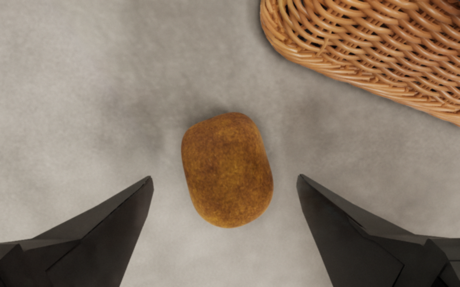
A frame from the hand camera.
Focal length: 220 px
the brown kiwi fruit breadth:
51 millimeters.
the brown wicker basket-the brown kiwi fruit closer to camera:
The brown kiwi fruit.
